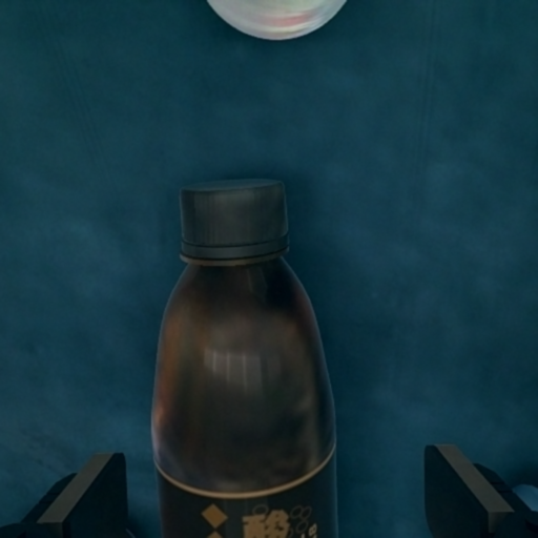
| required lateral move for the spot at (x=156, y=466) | Left. |
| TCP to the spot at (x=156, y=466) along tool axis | 2.0 cm. |
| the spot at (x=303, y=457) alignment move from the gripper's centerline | 0.8 cm to the right / 0.3 cm up. |
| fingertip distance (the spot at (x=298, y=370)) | 2.9 cm. |
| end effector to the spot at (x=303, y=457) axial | 0.8 cm. |
